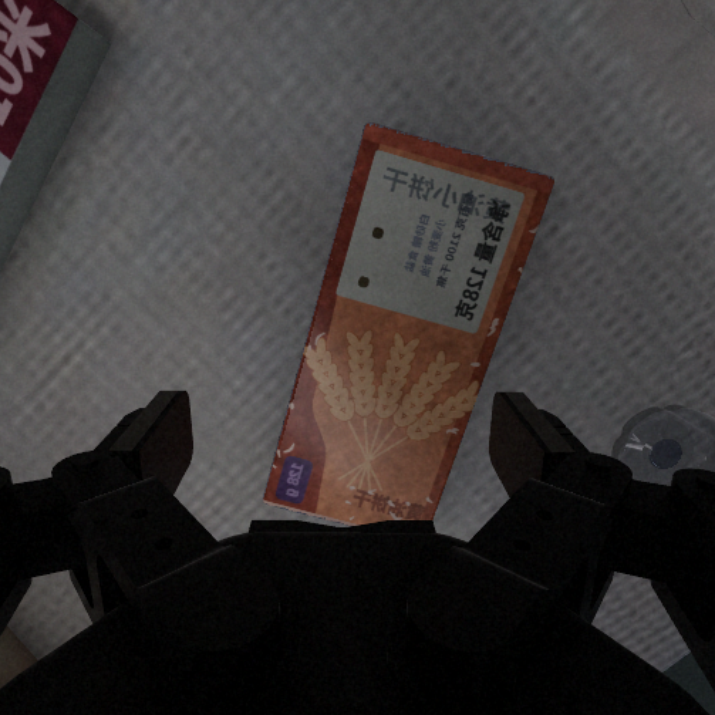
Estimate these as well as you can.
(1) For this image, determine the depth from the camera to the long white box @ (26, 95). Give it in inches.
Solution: 9.4
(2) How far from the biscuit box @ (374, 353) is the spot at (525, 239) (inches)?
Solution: 3.5
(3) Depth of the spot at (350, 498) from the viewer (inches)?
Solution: 11.1
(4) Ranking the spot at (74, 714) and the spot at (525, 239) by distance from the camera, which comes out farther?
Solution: spot at (525, 239)
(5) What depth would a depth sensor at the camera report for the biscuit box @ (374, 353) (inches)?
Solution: 10.3
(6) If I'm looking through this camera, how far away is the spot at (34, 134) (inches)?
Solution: 9.8
